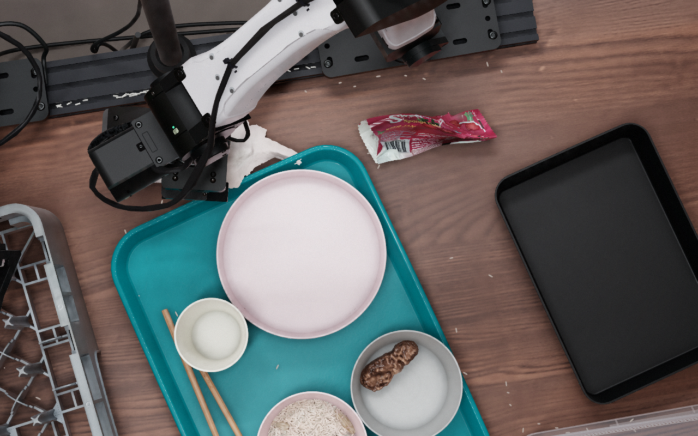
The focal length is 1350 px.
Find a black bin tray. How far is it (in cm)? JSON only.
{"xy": [570, 216], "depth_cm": 150.2}
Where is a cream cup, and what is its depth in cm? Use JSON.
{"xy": [226, 333], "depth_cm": 147.4}
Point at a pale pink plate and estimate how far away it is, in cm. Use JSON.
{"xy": [335, 258], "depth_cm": 148.5}
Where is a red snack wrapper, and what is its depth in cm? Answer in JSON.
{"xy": [417, 137], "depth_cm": 149.6}
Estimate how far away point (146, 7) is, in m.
1.198
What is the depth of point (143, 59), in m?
1.487
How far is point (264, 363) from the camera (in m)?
1.476
